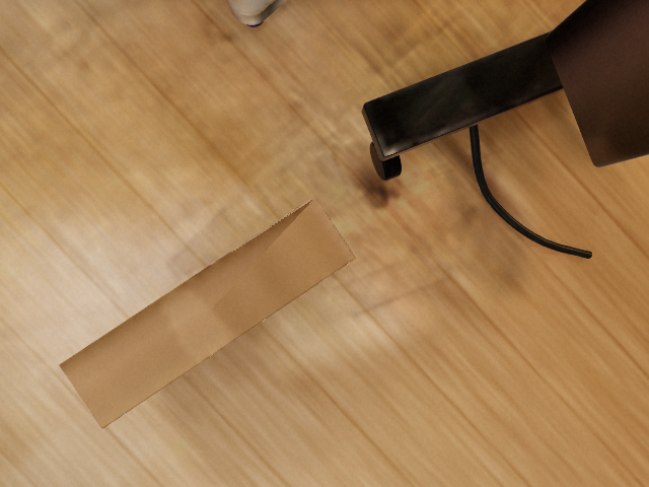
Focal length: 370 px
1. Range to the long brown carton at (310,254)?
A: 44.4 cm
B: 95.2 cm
A
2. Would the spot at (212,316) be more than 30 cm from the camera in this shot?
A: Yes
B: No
A
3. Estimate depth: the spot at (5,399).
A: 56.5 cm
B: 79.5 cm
A
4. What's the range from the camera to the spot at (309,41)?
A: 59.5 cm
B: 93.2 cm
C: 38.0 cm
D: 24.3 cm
A
